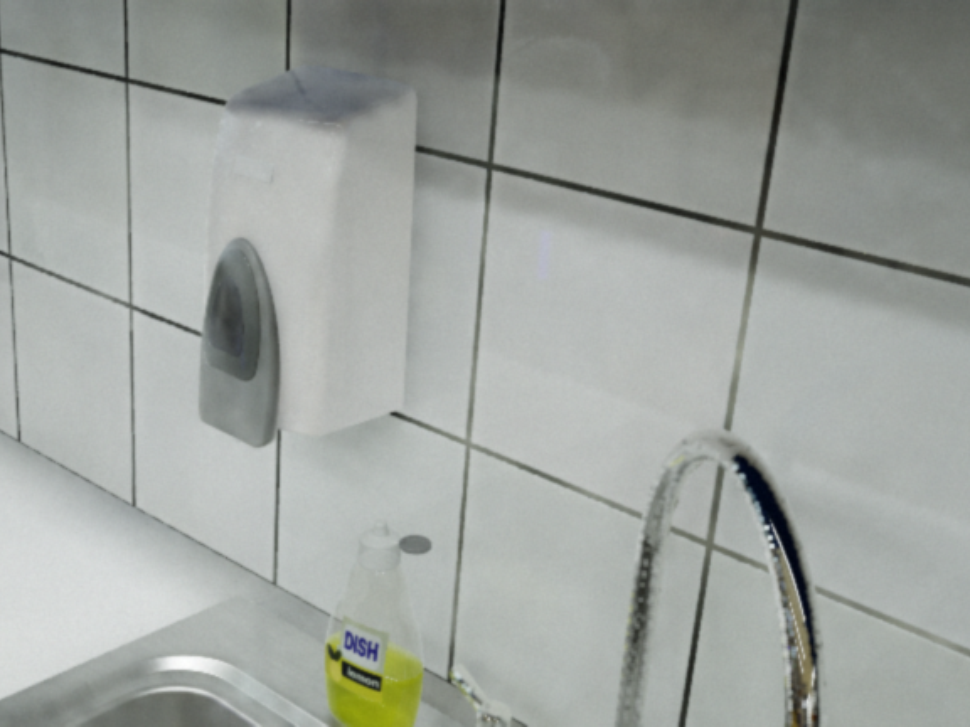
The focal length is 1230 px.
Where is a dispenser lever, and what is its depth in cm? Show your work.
Pixel: (250, 389)
Endpoints: (237, 442), (245, 239)
Size in the image = sqrt((245 - 237)^2 + (442 - 239)^2) = 203 px
Physical size ≈ 14.4 cm
Distance from the camera = focal length * physical size / size in the image = 1230 * 14.4 / 203 = 87.3 cm
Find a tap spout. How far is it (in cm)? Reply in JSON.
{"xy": [770, 527], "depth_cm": 52.8}
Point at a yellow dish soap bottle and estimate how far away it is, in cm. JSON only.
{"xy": [367, 625], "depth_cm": 84.2}
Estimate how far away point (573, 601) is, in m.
0.85
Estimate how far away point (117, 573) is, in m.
1.06
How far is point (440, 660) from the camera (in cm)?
94.9
